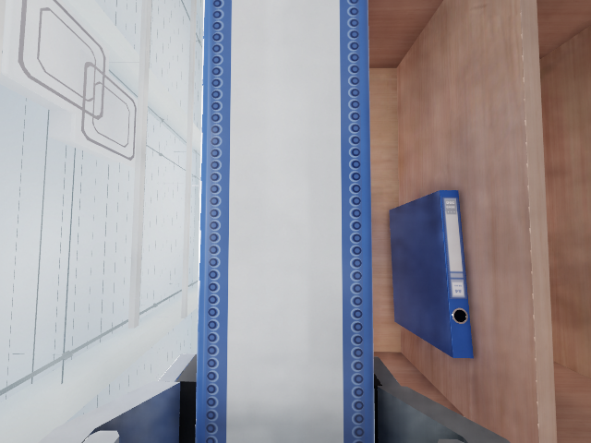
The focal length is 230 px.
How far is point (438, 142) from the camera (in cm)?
52.7
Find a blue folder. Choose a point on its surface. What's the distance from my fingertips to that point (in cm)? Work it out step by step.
Where the fingertips would meet: at (279, 373), depth ≈ 8.0 cm
Blue folder: at (431, 273), depth ≈ 48.6 cm
Ahead = object depth − fingertip depth = 48.6 − 8.0 = 40.6 cm
Right of the fingertips ≈ 32.0 cm
Down from the fingertips ≈ 5.7 cm
Distance = √(ahead² + right² + down²) = √(40.6² + 32.0² + 5.7²) = 52.0 cm
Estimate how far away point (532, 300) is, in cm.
32.6
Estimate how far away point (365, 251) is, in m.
0.05
